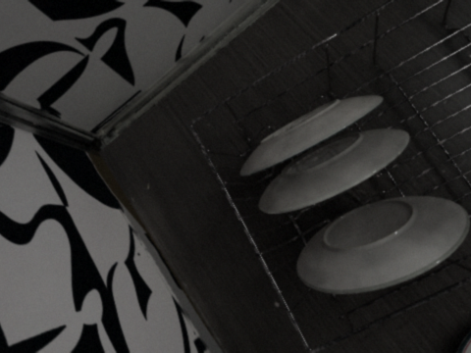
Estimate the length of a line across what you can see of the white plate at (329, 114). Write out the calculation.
True size ~ 17.8 cm
Edges: (242, 166), (375, 95)
Size in the image = sqrt((375 - 242)**2 + (166 - 95)**2) = 151 px
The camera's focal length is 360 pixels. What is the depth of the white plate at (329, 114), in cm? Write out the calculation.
Distance from the camera = focal length * true size / size in the image = 360 * 17.8 / 151 = 42.4 cm
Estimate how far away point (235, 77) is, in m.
0.618
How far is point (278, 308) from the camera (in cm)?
54.3
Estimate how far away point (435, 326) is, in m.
0.485
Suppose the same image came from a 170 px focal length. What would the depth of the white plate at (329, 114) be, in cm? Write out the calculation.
Distance from the camera = focal length * true size / size in the image = 170 * 17.8 / 151 = 20.0 cm
